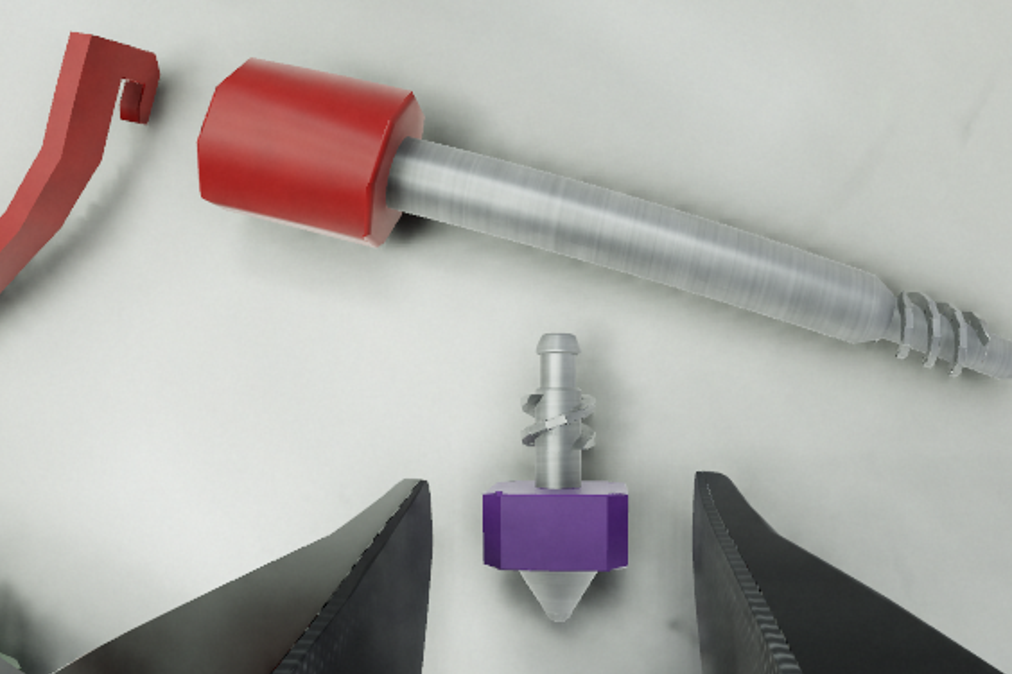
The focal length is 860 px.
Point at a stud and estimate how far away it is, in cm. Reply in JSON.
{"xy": [564, 554], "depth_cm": 12.0}
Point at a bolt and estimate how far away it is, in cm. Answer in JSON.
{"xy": [252, 135], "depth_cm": 11.3}
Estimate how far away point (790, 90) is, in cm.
13.9
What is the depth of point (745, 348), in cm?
14.0
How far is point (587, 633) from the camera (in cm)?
14.2
